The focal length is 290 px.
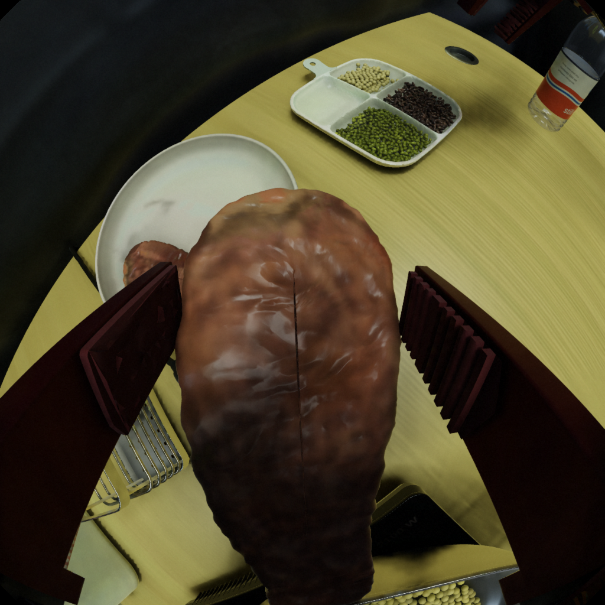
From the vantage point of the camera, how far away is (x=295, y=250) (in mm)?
80

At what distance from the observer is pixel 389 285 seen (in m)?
0.086

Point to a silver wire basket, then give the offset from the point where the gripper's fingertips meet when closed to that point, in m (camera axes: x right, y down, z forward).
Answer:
(137, 467), offset (-0.156, 0.160, 0.130)

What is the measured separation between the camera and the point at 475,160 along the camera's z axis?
24.7 centimetres

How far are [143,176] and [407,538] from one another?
0.406 m

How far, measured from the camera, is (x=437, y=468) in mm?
195

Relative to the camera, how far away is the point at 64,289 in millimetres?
269

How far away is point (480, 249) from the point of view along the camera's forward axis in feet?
0.748

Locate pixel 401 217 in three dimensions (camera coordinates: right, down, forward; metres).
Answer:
(0.090, -0.078, 0.242)

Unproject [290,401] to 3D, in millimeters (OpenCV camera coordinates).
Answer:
(-3, 25, 69)

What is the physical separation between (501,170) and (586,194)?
0.157 m

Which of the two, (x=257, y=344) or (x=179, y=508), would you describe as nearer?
(x=257, y=344)

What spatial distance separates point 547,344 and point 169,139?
0.557 m

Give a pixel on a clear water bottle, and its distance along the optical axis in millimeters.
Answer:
(549, 112), 220 millimeters

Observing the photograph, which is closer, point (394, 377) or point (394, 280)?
point (394, 377)

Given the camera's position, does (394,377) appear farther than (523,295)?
No

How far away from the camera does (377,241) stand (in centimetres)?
9.0

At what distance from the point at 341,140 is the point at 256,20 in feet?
0.683

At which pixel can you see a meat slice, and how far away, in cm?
(270, 285), 7.6 cm

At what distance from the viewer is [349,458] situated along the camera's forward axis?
69mm
